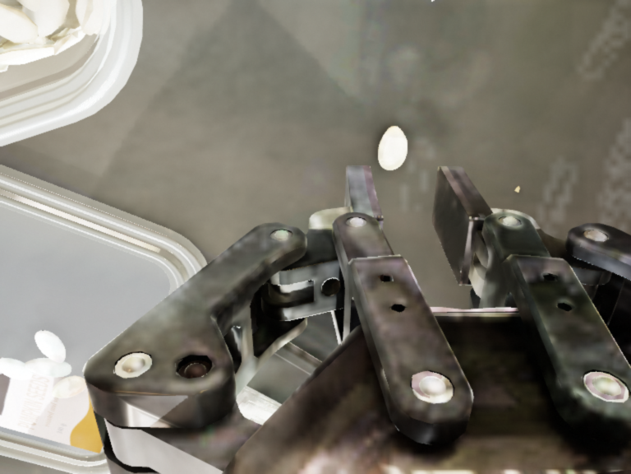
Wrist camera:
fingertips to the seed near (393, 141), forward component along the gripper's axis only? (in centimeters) 4.4 centimeters
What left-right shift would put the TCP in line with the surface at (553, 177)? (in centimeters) right 7.4 centimeters
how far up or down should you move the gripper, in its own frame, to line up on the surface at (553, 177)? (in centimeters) down 1.5 centimeters
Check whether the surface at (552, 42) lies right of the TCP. yes
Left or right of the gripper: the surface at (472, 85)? right
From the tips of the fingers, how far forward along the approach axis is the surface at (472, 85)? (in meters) 0.048 meters
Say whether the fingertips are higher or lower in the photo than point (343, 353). higher
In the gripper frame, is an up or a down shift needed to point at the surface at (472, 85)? up
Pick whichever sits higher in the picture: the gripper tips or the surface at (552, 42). the surface at (552, 42)
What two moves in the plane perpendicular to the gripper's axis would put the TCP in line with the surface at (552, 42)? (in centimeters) right 6.1 centimeters, up 4.0 centimeters
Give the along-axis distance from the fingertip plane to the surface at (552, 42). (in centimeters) 4.9 centimeters
